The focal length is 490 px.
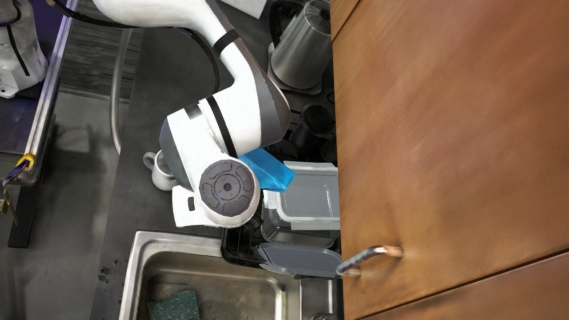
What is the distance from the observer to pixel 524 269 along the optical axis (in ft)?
1.194

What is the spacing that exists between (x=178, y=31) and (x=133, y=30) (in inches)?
43.71

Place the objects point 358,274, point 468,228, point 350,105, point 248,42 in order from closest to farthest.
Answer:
point 468,228 < point 358,274 < point 350,105 < point 248,42

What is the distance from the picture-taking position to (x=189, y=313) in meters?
1.154

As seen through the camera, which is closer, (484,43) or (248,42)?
(484,43)

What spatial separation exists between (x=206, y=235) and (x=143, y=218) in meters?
0.147

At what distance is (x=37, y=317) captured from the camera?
171.2 cm

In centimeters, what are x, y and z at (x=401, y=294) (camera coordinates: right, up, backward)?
(12.2, -14.0, -51.4)

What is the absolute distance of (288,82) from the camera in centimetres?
137.0

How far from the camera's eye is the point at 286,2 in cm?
126.3

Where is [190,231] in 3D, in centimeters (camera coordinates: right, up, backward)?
(-21.6, -16.5, -113.2)

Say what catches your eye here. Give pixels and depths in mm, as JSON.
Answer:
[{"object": "grey container lid", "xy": [290, 264], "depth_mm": 1028}, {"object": "cabinet door", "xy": [337, 16], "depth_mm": 823}, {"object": "curved metal bar", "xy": [116, 89], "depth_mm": 1312}, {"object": "dark cup", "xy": [314, 126], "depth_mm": 1155}]

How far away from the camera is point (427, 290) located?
472 millimetres

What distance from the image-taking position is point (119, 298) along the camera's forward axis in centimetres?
102.1

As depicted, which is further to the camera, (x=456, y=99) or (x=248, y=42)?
(x=248, y=42)

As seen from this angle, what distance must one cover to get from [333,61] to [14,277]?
1.508m

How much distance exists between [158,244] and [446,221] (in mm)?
777

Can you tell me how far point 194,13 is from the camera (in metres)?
0.652
